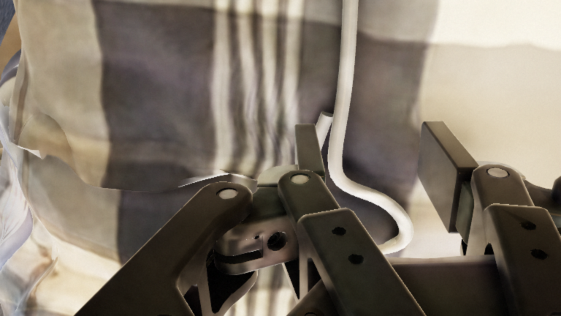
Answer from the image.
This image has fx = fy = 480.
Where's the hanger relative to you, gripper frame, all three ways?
0.2 centimetres to the left / 3.5 centimetres up / 5.6 centimetres forward
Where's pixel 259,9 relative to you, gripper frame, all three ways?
4.0 centimetres to the left / 3.8 centimetres up / 6.1 centimetres forward
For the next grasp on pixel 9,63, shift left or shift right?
Left
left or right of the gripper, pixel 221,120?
Left
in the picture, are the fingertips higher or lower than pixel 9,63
Lower
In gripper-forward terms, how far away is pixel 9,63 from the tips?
27.7 centimetres
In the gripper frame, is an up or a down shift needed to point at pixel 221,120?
Down
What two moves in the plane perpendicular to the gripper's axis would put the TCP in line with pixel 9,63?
28.0 centimetres to the left / 4.6 centimetres down
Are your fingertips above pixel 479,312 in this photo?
Yes
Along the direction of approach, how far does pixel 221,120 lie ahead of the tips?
6.1 centimetres
